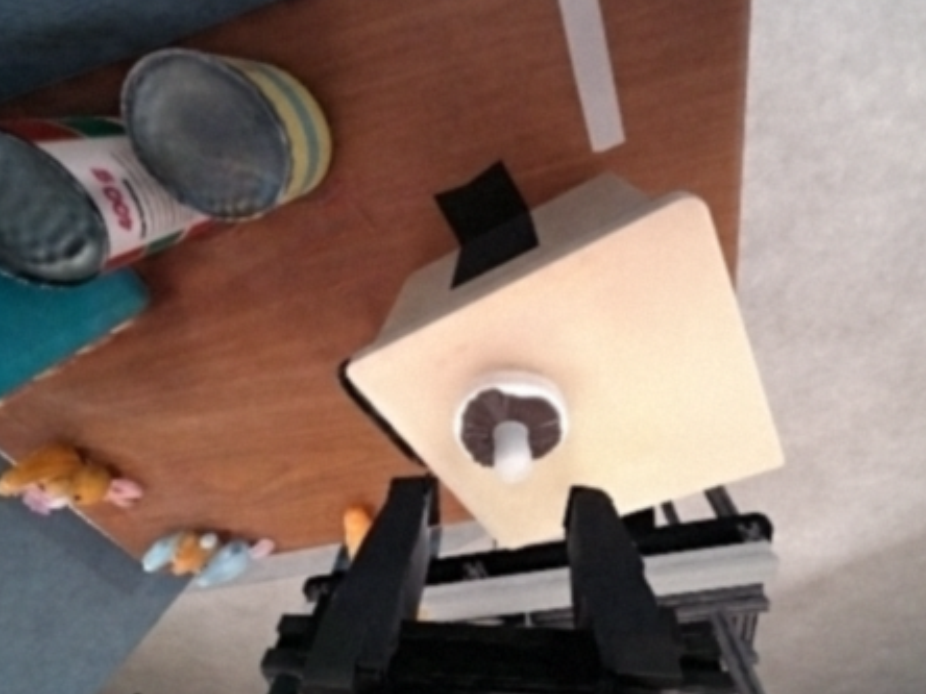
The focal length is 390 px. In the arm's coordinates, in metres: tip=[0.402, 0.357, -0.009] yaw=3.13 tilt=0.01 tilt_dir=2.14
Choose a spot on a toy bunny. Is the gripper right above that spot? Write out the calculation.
Toy bunny: pixel (69, 478)
Going straight down, the gripper lands at: (500, 471)
Offset right in the picture ≈ -0.341 m
Offset up in the picture ≈ -0.151 m
Picture right, in the arm's axes = (cos(yaw), sin(yaw)) = (cos(3.13), sin(3.13)) = (-1.000, 0.012)
Picture up, in the arm's axes = (-sin(yaw), cos(yaw)) = (-0.012, -1.000)
Move = offset right * picture right + offset up * picture up = -0.341 * (-1.000, 0.012) + (-0.151) * (-0.012, -1.000) = (0.343, 0.147) m
New position = tip + move = (0.402, 0.357) + (0.343, 0.147) = (0.745, 0.504) m
Length of the move = sqrt(0.343^2 + 0.147^2) = 0.373 m
Lined up (within 0.02 m)? 0.373 >= 0.02, so no
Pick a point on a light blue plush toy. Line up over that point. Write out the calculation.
Light blue plush toy: pixel (224, 567)
Going straight down, the gripper lands at: (500, 471)
Offset right in the picture ≈ -0.258 m
Offset up in the picture ≈ -0.270 m
Picture right, in the arm's axes = (cos(yaw), sin(yaw)) = (cos(3.13), sin(3.13)) = (-1.000, 0.012)
Picture up, in the arm's axes = (-sin(yaw), cos(yaw)) = (-0.012, -1.000)
Move = offset right * picture right + offset up * picture up = -0.258 * (-1.000, 0.012) + (-0.270) * (-0.012, -1.000) = (0.261, 0.267) m
New position = tip + move = (0.402, 0.357) + (0.261, 0.267) = (0.663, 0.624) m
Length of the move = sqrt(0.261^2 + 0.267^2) = 0.373 m
Lined up already (within 0.02 m)? 0.373 >= 0.02, so no
